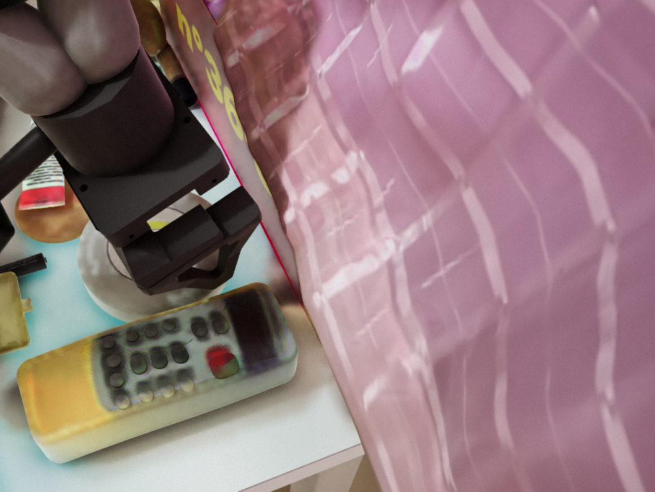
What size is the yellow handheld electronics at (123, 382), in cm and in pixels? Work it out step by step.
True size ≈ 14.0 cm
Endpoints: (26, 417), (288, 324)
Apparent size = √((288 - 26)² + (417 - 324)²) = 278 px
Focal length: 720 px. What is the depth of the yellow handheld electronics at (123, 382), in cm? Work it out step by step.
Distance = focal length × true size / apparent size = 720 × 14.0 / 278 = 36.3 cm
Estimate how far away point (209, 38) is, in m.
0.43
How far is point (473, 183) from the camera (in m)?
0.25
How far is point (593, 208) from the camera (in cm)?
19.0
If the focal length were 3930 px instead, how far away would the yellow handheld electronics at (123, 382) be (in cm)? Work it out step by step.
Distance = focal length × true size / apparent size = 3930 × 14.0 / 278 = 197.9 cm
